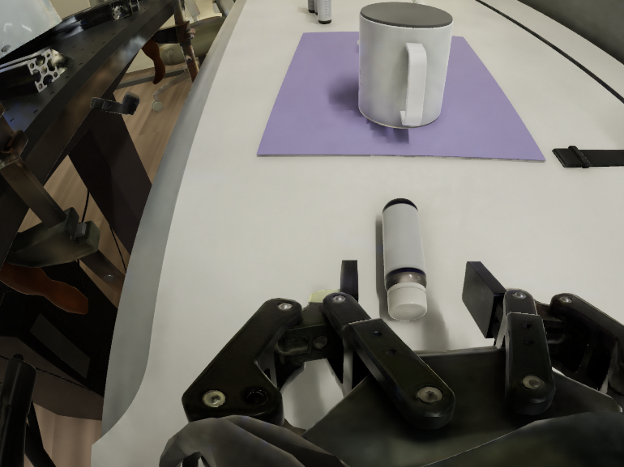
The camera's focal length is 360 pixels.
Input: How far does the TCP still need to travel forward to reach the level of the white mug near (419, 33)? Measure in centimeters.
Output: approximately 12 cm
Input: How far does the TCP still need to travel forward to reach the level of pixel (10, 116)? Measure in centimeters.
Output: approximately 5 cm
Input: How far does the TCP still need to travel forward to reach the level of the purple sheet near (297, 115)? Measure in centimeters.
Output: approximately 19 cm
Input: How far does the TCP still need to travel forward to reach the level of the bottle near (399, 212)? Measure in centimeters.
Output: approximately 6 cm
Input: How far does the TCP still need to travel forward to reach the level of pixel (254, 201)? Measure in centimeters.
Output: approximately 10 cm
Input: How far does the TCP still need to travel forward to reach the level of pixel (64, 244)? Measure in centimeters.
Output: approximately 3 cm
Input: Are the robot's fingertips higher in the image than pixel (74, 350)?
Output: yes
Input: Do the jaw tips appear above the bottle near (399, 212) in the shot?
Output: no
